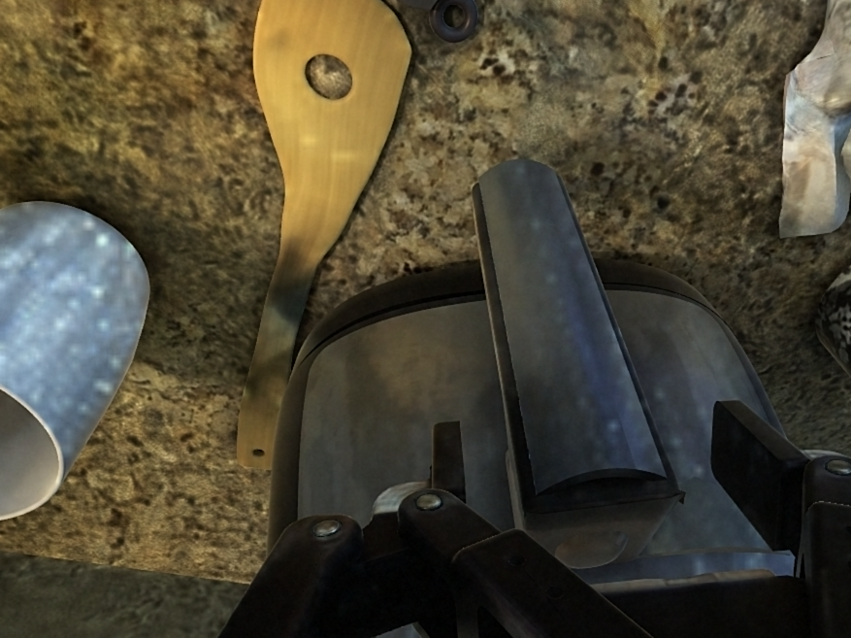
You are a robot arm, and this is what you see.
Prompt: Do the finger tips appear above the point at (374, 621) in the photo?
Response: Yes

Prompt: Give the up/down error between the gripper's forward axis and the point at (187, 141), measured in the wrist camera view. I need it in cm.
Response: Up 7.9 cm

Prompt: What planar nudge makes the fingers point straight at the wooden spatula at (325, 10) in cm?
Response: Left 8.5 cm, then up 13.0 cm

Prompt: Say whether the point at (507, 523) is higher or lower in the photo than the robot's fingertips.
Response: Lower

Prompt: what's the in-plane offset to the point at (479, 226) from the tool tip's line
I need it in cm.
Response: Left 2.5 cm, then up 4.8 cm

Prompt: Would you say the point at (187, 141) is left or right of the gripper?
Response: Left

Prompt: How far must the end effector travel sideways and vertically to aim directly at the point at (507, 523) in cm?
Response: Left 1.9 cm, then down 4.1 cm

